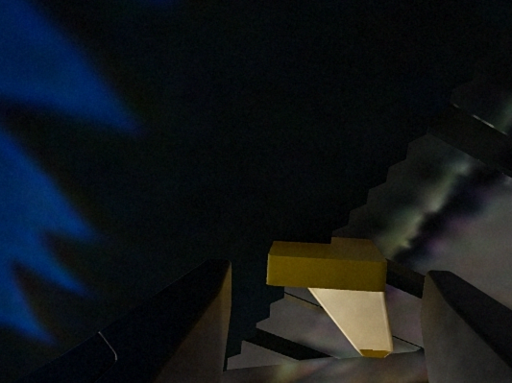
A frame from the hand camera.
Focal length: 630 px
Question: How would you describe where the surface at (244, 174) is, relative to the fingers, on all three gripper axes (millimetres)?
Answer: 15 left, 20 up, 8 forward

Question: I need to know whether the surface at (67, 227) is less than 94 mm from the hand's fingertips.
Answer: yes

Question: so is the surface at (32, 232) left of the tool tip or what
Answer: yes

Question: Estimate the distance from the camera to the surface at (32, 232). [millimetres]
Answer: 134

